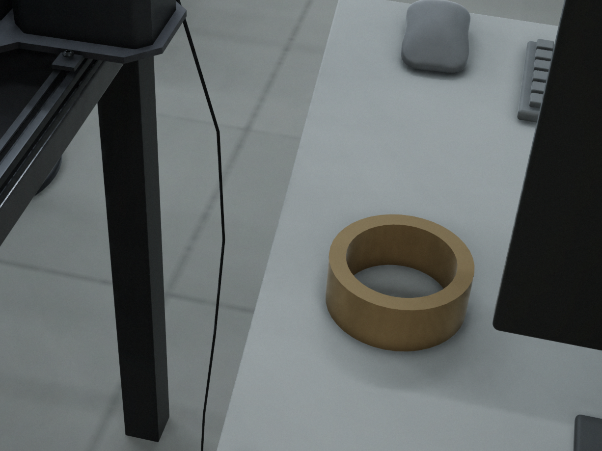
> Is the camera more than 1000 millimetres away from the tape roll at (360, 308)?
Nope
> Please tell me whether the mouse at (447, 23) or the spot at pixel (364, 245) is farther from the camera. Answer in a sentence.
Ranking the mouse at (447, 23) and the spot at pixel (364, 245) by depth, the farther comes out as the mouse at (447, 23).
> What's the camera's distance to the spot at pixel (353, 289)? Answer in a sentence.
By my estimate, the spot at pixel (353, 289) is 667 millimetres from the camera.
